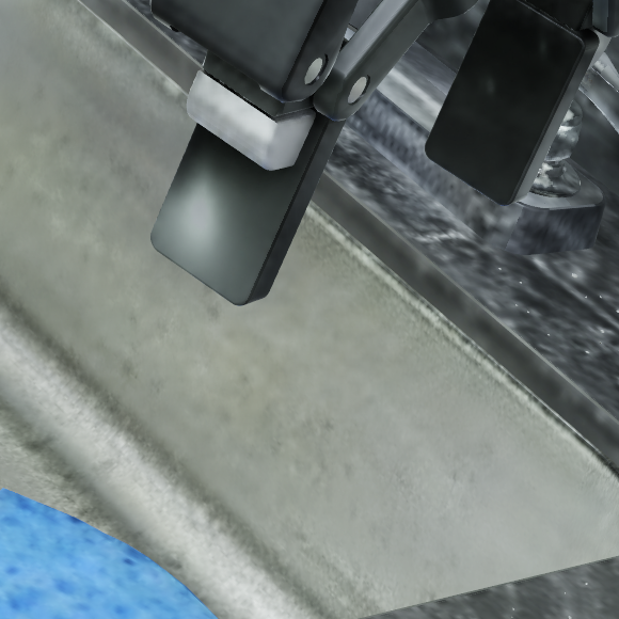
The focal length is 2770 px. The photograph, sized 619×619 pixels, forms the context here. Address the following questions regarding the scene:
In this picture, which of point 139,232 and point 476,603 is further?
point 139,232

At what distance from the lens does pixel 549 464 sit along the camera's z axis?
32.18 inches

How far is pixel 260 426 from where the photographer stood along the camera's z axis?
894mm

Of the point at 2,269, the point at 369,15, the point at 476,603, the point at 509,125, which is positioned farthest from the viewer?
the point at 2,269

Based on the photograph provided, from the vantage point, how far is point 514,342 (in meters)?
0.82

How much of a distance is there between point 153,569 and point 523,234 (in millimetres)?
300

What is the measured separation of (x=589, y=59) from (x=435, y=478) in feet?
1.11

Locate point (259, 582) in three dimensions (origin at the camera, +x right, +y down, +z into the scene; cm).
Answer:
(-1.6, 8.8, 89.2)

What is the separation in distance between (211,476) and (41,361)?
0.09 meters

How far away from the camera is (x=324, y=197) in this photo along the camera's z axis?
2.854 ft

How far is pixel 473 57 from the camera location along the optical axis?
530 mm

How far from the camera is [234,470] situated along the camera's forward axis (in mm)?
903

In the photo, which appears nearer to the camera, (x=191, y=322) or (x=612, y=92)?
(x=612, y=92)

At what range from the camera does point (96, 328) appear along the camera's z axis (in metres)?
0.94

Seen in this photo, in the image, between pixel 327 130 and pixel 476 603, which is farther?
pixel 476 603

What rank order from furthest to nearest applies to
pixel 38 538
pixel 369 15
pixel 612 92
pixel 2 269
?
pixel 2 269 → pixel 612 92 → pixel 38 538 → pixel 369 15

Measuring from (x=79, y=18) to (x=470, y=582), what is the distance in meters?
0.24

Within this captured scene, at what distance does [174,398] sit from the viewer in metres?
0.92

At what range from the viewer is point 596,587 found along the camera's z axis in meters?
0.71

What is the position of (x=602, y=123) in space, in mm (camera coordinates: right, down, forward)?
(100, -64, 947)

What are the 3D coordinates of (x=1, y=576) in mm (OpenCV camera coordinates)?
(-64, 55, 575)

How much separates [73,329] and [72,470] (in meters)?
0.05

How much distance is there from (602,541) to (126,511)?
0.605ft
